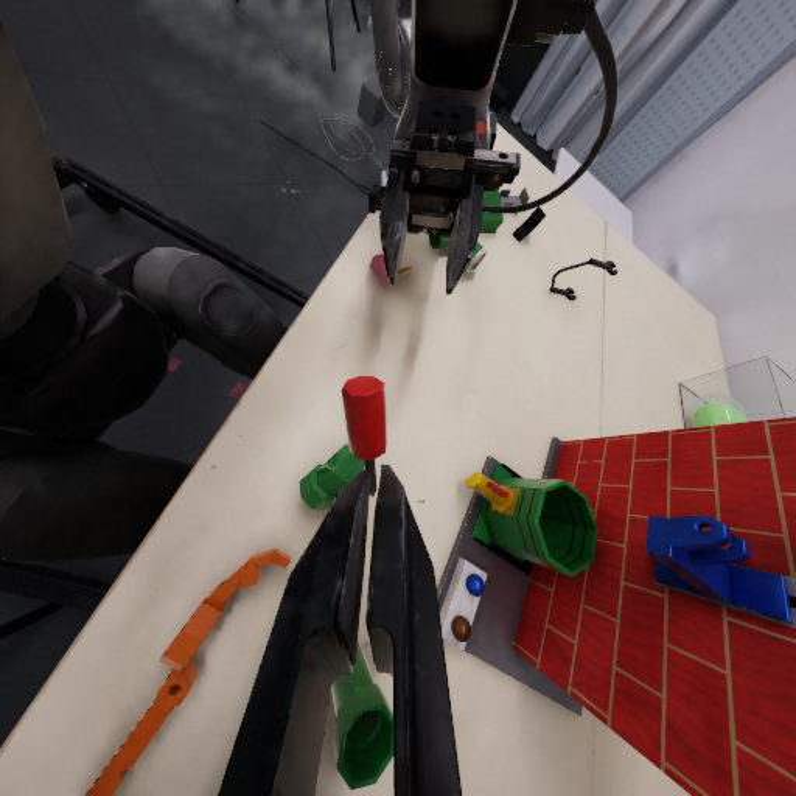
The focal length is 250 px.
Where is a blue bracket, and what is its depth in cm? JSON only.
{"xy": [712, 577], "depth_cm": 13.4}
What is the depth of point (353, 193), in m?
1.324
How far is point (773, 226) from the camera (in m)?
0.620
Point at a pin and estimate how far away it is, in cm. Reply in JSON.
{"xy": [363, 429], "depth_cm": 7.9}
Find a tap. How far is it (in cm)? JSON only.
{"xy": [504, 496], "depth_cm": 20.2}
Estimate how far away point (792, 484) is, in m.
0.144
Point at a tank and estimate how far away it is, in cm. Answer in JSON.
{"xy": [557, 512], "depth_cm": 22.5}
